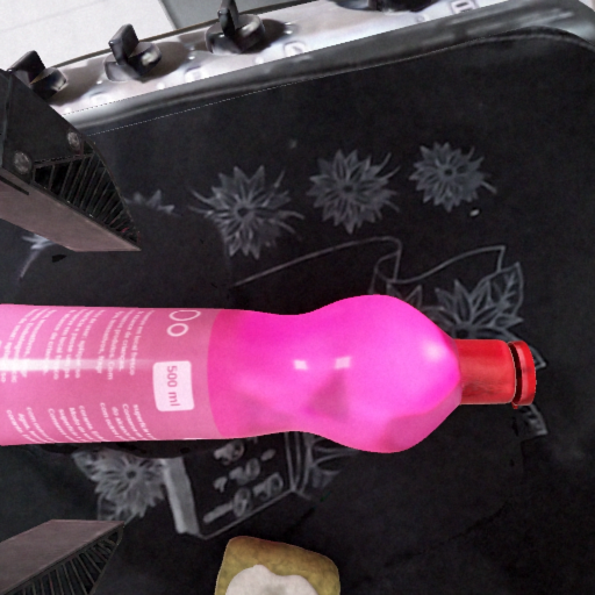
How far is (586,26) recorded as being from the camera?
0.740 ft

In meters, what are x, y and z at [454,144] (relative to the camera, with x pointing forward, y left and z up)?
(0.237, -0.077, 0.075)

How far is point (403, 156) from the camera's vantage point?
0.240 meters

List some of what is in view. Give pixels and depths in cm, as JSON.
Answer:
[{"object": "pink bottle", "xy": [273, 370], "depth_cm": 20.0}]

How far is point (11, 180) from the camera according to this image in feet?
0.383

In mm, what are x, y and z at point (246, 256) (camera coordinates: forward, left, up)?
(256, 27, 22)

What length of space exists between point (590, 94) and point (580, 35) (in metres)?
0.028

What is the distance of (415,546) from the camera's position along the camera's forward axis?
0.863 ft

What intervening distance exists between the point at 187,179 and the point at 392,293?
0.123 metres

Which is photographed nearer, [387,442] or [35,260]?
[387,442]

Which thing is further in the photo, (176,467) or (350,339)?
(176,467)

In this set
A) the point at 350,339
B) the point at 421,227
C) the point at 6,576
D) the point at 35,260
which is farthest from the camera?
the point at 35,260

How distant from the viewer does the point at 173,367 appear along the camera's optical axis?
0.202m

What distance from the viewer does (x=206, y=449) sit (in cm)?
27.2

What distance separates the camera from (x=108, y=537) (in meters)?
0.158

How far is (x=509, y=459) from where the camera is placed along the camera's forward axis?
0.251 metres

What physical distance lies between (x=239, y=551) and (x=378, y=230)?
18.4 cm

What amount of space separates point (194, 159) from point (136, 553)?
0.229 m
